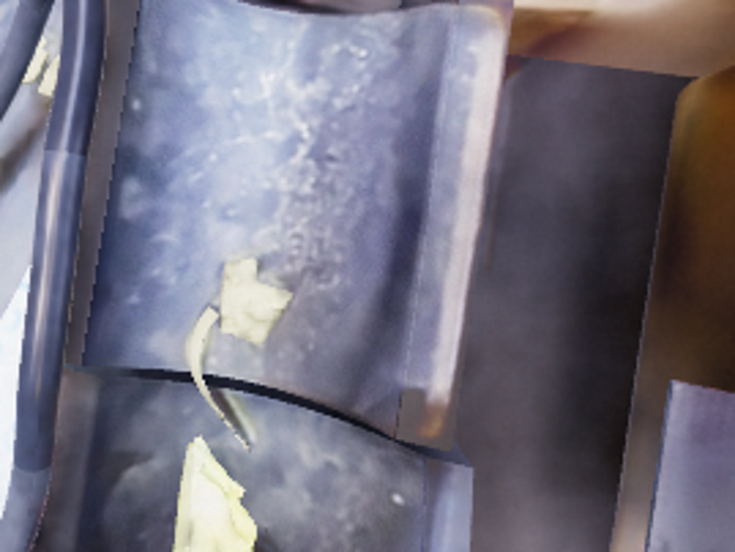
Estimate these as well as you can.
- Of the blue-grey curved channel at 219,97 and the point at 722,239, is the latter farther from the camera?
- yes
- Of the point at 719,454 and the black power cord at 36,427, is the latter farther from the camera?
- no
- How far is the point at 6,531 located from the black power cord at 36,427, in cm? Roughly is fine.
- roughly 2 centimeters
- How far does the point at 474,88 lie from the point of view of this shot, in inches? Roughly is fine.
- roughly 3 inches
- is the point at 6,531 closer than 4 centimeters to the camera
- no
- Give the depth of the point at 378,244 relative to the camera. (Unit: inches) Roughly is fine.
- roughly 3 inches
